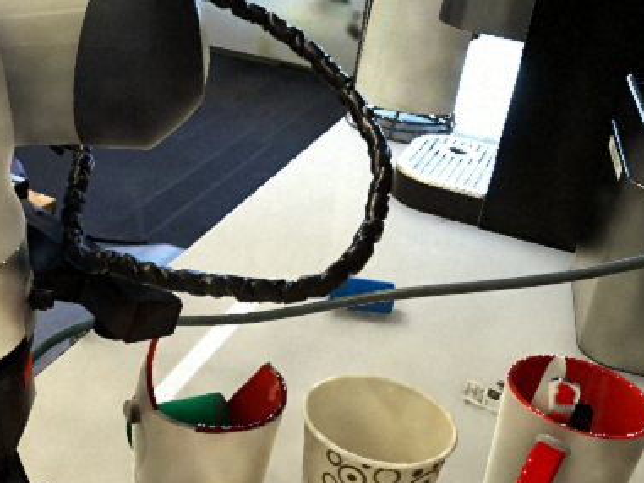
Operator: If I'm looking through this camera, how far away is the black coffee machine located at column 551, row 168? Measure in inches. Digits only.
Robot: 43.5
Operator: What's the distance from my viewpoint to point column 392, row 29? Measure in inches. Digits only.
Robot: 53.7
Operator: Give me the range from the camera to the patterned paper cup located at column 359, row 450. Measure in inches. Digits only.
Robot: 23.9
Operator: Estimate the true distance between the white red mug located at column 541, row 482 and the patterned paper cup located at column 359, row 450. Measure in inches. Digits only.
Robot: 4.3
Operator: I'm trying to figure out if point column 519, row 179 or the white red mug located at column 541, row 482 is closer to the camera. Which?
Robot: white red mug located at column 541, row 482
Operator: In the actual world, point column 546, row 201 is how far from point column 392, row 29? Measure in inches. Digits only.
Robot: 15.0
